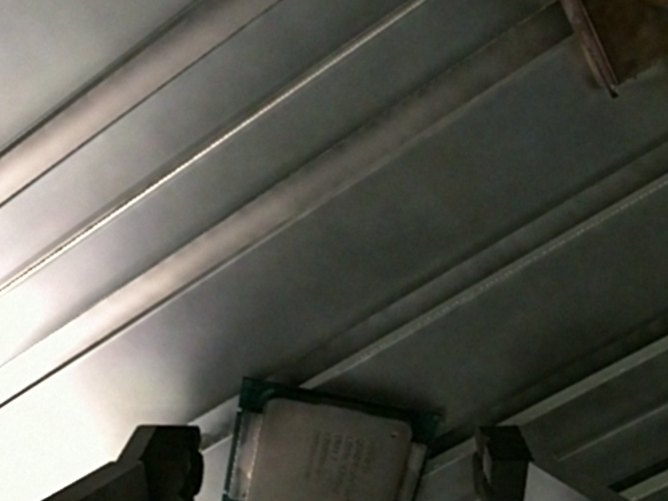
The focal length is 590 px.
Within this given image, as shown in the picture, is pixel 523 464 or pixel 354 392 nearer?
pixel 523 464

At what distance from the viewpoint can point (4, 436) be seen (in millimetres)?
157

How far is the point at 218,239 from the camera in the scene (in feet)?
0.49

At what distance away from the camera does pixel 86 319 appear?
157 millimetres

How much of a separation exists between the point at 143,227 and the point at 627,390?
0.423 feet

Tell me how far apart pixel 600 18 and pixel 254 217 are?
8.6 cm

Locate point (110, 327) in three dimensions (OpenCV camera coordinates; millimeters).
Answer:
(-60, 21, 157)

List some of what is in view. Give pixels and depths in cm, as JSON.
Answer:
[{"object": "cpu", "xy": [365, 446], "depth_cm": 15.0}]

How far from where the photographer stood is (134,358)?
15.0 centimetres

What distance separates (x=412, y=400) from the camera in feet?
0.50

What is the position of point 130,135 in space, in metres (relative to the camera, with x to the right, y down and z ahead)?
(-0.045, -0.025, 0.135)

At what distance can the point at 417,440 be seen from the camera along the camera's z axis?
0.15 metres

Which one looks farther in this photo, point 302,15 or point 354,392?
point 354,392

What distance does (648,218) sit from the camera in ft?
0.45

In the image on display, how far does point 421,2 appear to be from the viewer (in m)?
0.13

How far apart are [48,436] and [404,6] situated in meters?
0.14

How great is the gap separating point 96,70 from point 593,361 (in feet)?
0.47
